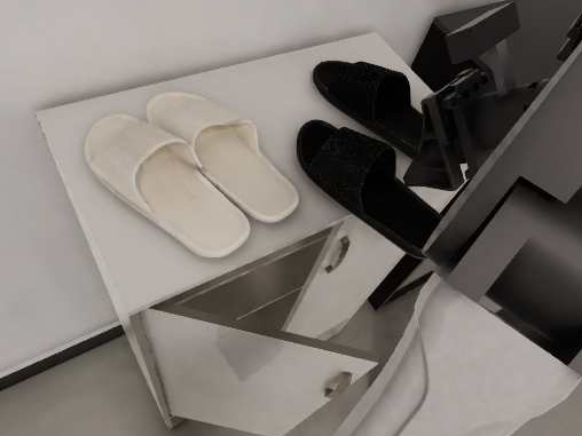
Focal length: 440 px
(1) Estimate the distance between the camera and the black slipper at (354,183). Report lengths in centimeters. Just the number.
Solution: 55.8
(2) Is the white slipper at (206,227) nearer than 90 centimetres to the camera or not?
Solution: Yes.
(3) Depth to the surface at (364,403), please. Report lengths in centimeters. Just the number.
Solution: 20.8
